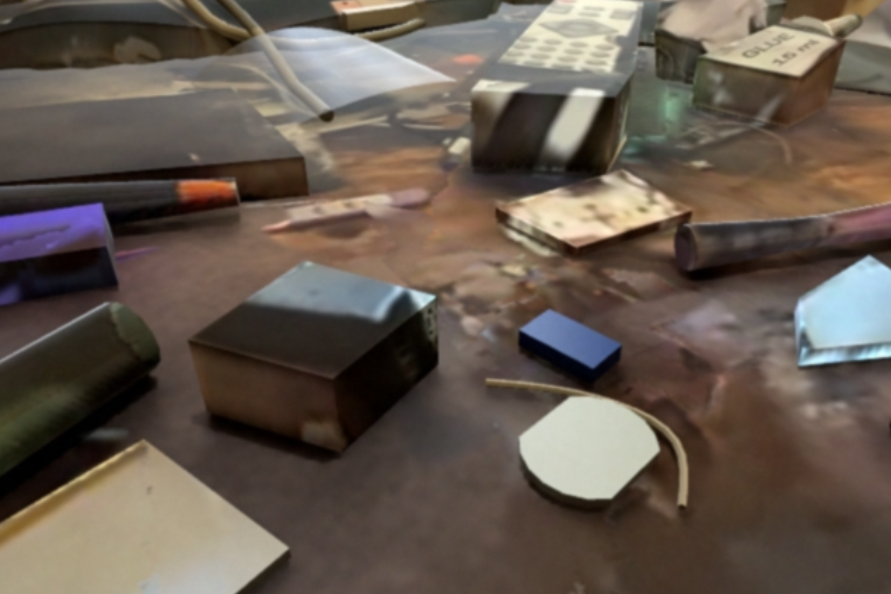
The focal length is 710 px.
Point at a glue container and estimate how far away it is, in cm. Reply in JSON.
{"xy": [804, 58], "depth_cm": 25.9}
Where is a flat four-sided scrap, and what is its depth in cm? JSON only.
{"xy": [879, 315], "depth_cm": 15.0}
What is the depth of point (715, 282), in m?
0.168
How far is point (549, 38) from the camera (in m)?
0.260
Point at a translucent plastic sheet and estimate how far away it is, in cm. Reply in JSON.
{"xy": [304, 66], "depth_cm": 25.9}
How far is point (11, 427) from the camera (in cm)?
10.7
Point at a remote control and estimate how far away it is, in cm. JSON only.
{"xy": [579, 83], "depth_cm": 21.5}
